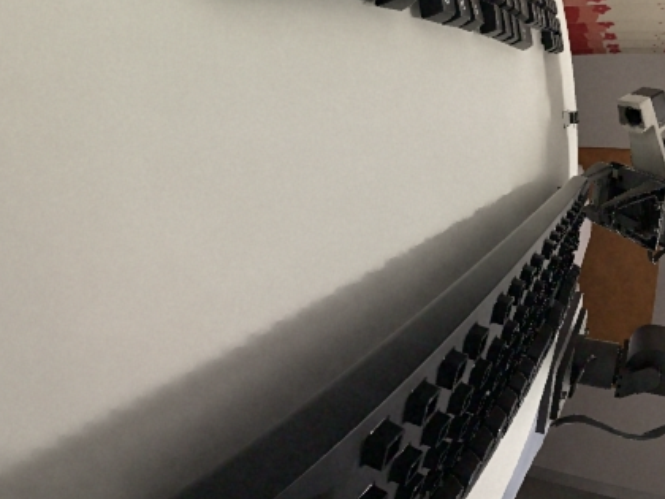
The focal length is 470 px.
Q1. Out of the point at (x=236, y=346) and the point at (x=57, y=471), which is closer in?
A1. point at (x=57, y=471)

Q2. How far away from the viewer does the point at (x=203, y=317) sit, in cm? Leave out the unit.
A2. 9.6

Q3. Where along the depth axis is the point at (x=174, y=327), counting from the camera, in cm? Leave out the unit.
A3. 9.0

Q4. In this picture, how far from the camera is the point at (x=140, y=78), in cm? Leave out the unit.
A4. 8.0

Q5. Is the point at (x=485, y=102) at a shallower depth than the point at (x=361, y=141)?
A5. nope

Q6. If you measured straight from the point at (x=361, y=141) to the point at (x=236, y=346) with a ruler, what would you get, in cm? Leave out the unit.
A6. 7.2

Q7. Estimate the distance that separates the point at (x=174, y=327) and the point at (x=140, y=78). Report lengths in cm. Leave out the unit.
A7. 4.9

